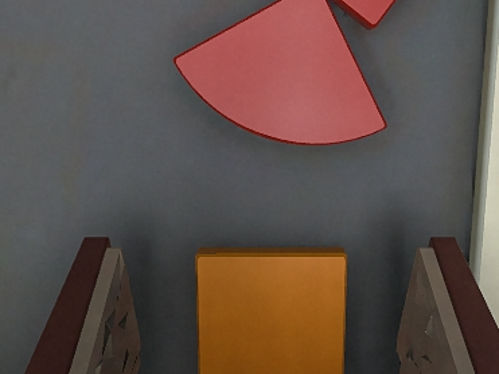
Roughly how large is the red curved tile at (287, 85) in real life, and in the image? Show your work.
Real span ≈ 2.3 cm
Edge pixels: (224, 117), (352, 53)
Span in the image = √((352 - 224)² + (117 - 53)²) = 143 px
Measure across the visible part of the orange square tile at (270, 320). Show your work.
Real span ≈ 2.6 cm
Edge pixels: (196, 320), (345, 320)
Span in the image = 345 - 196 = 149 px
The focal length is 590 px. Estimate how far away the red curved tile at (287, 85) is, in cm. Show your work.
Depth = focal length × real span / span in the image = 590 × 2.3 / 143 = 9.5 cm
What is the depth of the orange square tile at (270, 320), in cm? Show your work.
Depth = focal length × real span / span in the image = 590 × 2.6 / 149 = 10.3 cm
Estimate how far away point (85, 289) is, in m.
0.077
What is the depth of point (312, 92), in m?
0.096
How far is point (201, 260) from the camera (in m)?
0.102
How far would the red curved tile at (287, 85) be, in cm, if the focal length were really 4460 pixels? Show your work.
Depth = focal length × real span / span in the image = 4460 × 2.3 / 143 = 71.7 cm
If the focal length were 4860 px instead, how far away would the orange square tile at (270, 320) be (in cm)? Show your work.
Depth = focal length × real span / span in the image = 4860 × 2.6 / 149 = 84.8 cm
